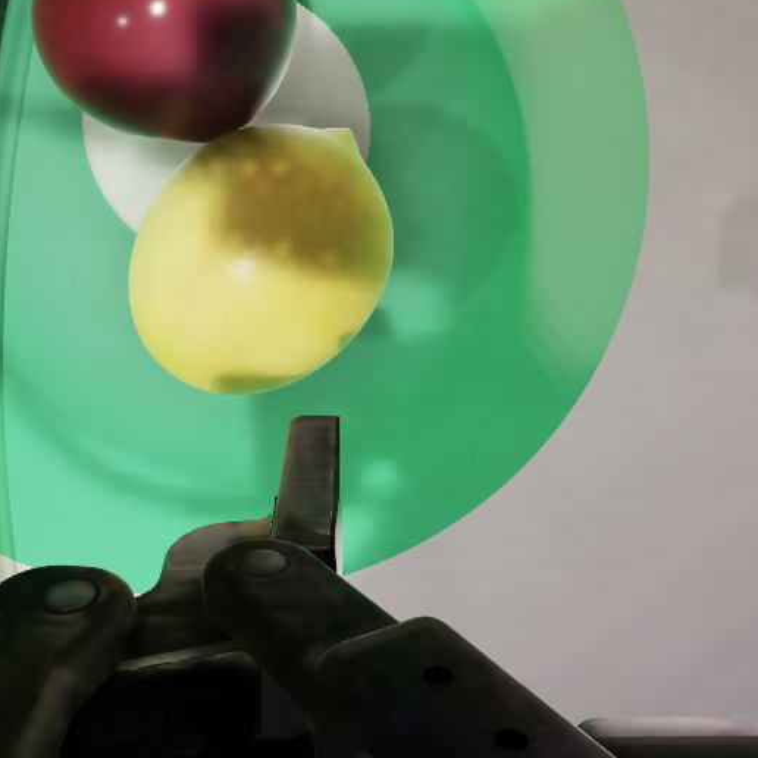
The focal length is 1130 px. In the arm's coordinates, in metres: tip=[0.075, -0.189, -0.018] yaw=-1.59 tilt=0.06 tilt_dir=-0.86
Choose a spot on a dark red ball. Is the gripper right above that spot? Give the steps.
Dark red ball: pixel (137, 33)
Going straight down, the gripper lands at: (511, 326)
Offset right in the image ≈ -0.072 m
Offset up in the image ≈ 0.058 m
Image right, in the arm's axes = (cos(yaw), sin(yaw)) = (cos(-1.59), sin(-1.59)) = (-0.019, -1.000)
Image up, in the arm's axes = (-sin(yaw), cos(yaw)) = (1.000, -0.019)
Move = offset right × image right + offset up × image up = -0.072 × (-0.019, -1.000) + 0.058 × (1.000, -0.019) = (0.059, 0.071) m
Goal = tip + move = (0.075, -0.189) + (0.059, 0.071) = (0.134, -0.118) m
Distance to move = √(0.059² + 0.071²) = 0.092 m
Lined up (within 0.02 m)? 0.092 ≥ 0.02, so no
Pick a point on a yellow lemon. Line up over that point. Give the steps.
Yellow lemon: pixel (216, 312)
Going straight down, the gripper lands at: (511, 326)
Offset right in the image ≈ -0.059 m
Offset up in the image ≈ 0.006 m
Image right, in the arm's axes = (cos(yaw), sin(yaw)) = (cos(-1.59), sin(-1.59)) = (-0.019, -1.000)
Image up, in the arm's axes = (-sin(yaw), cos(yaw)) = (1.000, -0.019)
Move = offset right × image right + offset up × image up = -0.059 × (-0.019, -1.000) + 0.006 × (1.000, -0.019) = (0.007, 0.059) m
Goal = tip + move = (0.075, -0.189) + (0.007, 0.059) = (0.082, -0.130) m
Distance to move = √(0.007² + 0.059²) = 0.059 m
Lined up already (within 0.02 m)? 0.059 ≥ 0.02, so no
